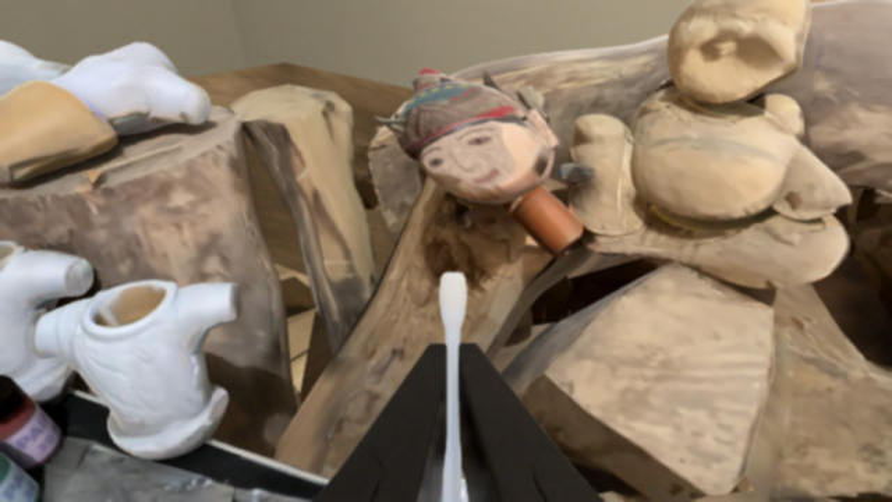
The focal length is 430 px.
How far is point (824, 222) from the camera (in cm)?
24.4
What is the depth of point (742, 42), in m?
0.215
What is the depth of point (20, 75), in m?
0.344
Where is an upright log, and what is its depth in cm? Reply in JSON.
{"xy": [311, 176], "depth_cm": 42.9}
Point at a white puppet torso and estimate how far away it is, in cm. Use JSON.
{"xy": [126, 356], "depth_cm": 23.8}
